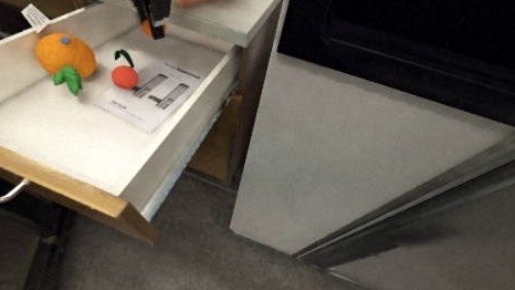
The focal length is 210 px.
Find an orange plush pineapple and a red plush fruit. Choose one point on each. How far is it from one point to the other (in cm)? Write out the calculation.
Orange plush pineapple: at (58, 58), depth ≈ 41.8 cm
Red plush fruit: at (121, 79), depth ≈ 44.5 cm
Difference across the image ≈ 11.6 cm
Depth difference = 44.5 - 41.8 = 2.7 cm
Distance = √(difference across the image² + depth difference²) = √(11.6² + 2.7²) = 11.9 cm
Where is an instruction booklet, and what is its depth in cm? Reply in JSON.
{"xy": [139, 103], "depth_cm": 45.8}
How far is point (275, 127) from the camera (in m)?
0.330
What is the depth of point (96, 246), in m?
0.874
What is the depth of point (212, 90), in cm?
42.4
